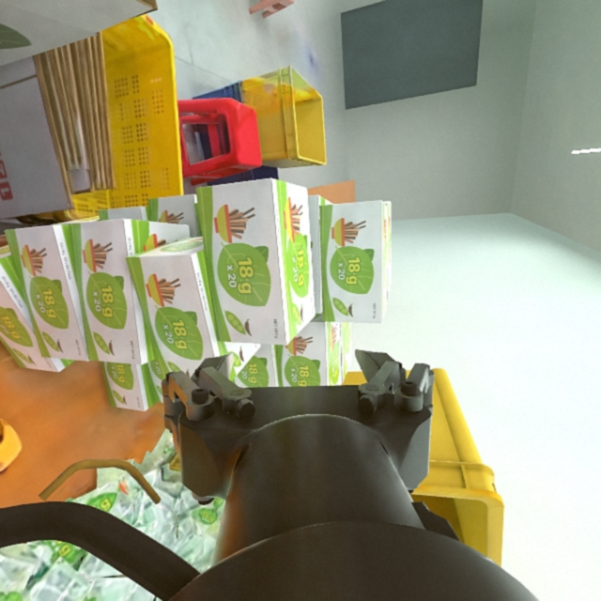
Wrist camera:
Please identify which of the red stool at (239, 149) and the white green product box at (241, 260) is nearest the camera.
the white green product box
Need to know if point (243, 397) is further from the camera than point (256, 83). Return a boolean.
false
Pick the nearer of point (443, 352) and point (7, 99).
point (7, 99)
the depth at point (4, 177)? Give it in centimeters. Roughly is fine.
59 centimetres
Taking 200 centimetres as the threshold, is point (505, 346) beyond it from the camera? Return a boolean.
false
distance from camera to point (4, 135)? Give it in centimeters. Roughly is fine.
56 centimetres
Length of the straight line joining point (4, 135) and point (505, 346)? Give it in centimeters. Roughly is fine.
199 centimetres
